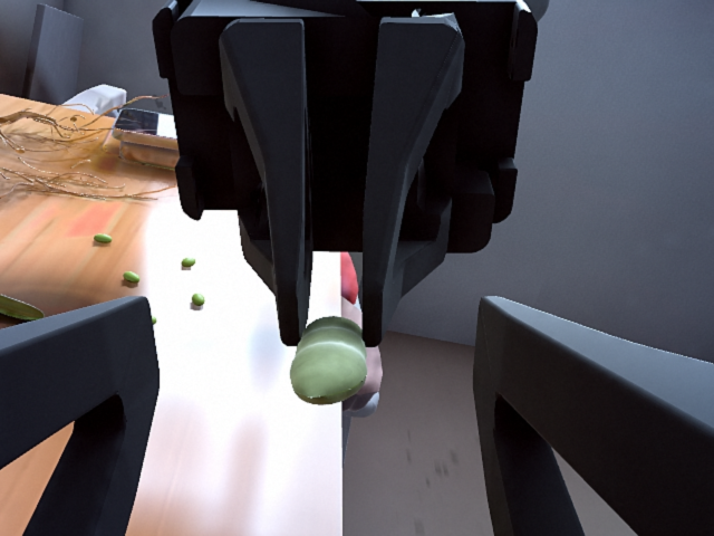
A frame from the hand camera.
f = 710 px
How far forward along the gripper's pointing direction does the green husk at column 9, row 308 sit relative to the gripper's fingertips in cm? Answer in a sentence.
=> Depth-wise, along the approach, the green husk at column 9, row 308 lies in front of the fingers by 22.7 cm.
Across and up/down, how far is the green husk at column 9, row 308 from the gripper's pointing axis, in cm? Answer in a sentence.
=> The alignment correction needed for the green husk at column 9, row 308 in the gripper's own frame is 16.9 cm left and 12.4 cm down.
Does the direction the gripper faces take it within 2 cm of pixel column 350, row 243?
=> No
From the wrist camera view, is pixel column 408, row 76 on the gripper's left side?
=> No
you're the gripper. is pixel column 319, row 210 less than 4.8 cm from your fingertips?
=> No
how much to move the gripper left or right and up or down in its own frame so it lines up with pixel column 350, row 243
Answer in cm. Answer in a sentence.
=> The alignment correction needed for pixel column 350, row 243 in the end effector's frame is 0.4 cm right and 3.4 cm down.
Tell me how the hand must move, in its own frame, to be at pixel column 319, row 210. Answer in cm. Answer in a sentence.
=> In the tool frame, the offset from the fingertips to pixel column 319, row 210 is 0.5 cm left, 2.3 cm down and 10.5 cm forward.
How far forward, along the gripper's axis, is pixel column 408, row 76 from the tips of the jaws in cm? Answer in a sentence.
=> The fingertips would draw level with pixel column 408, row 76 after a forward move of 7.6 cm.
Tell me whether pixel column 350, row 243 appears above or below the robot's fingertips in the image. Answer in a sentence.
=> In the image, pixel column 350, row 243 is above the robot's fingertips.
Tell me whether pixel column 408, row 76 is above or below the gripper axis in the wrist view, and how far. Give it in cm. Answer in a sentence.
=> In the end effector frame, the vertical misalignment between the approach axis and pixel column 408, row 76 is 2.1 cm up.
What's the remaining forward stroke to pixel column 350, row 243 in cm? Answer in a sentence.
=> Along where the gripper points, the separation between its tips and pixel column 350, row 243 is 10.7 cm.
